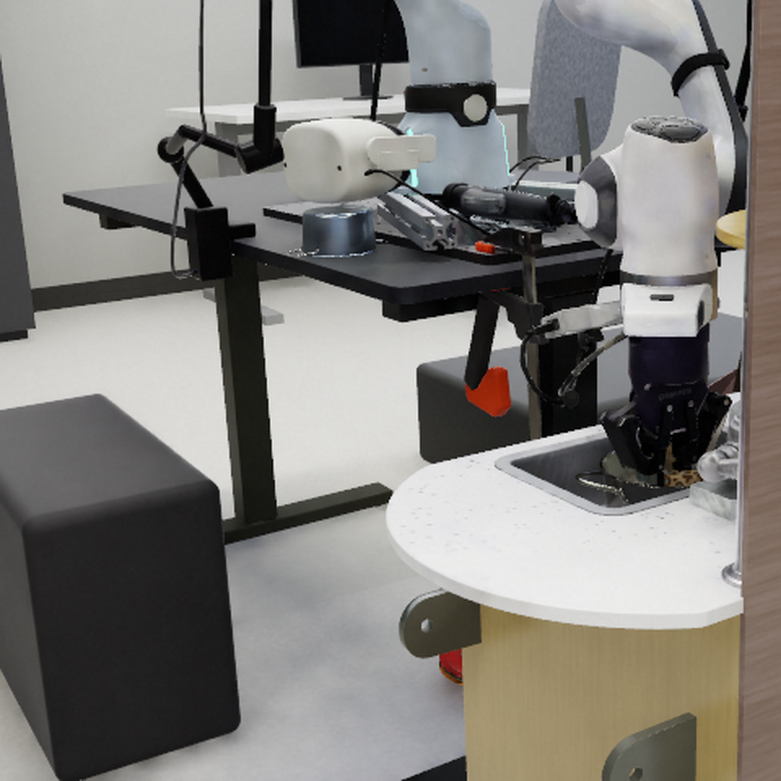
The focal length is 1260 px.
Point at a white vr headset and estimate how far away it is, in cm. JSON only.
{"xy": [331, 176], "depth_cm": 148.2}
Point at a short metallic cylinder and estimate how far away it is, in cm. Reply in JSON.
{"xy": [335, 225], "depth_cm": 150.7}
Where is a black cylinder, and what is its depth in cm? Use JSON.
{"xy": [554, 210], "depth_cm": 153.2}
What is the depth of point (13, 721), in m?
1.87
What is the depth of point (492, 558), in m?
0.97
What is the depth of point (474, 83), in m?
1.65
